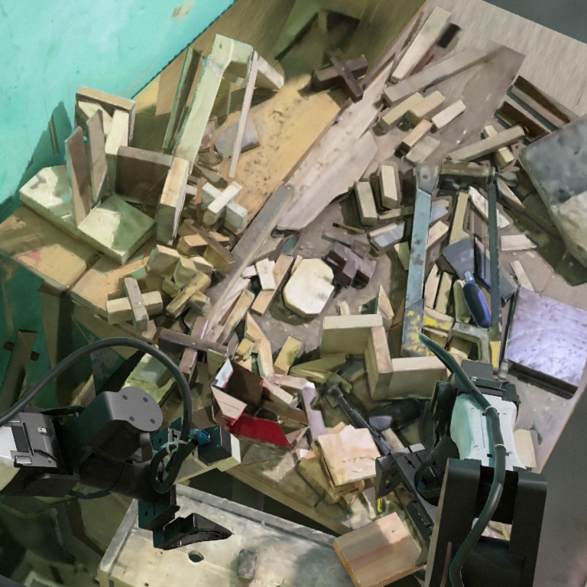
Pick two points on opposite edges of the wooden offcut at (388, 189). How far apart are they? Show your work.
Physical span ≈ 7.3 cm
Edge pixels: (386, 166), (391, 209)
Span in pixels = √((391 - 386)² + (209 - 166)²) = 43 px
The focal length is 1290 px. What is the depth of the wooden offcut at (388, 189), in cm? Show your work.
Depth = focal length × physical span / span in pixels = 1290 × 7.3 / 43 = 219.0 cm
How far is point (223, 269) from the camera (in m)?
1.908
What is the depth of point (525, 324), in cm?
194.8
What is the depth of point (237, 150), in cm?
199.7
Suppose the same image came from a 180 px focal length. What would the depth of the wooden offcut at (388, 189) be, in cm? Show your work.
Depth = focal length × physical span / span in pixels = 180 × 7.3 / 43 = 30.6 cm
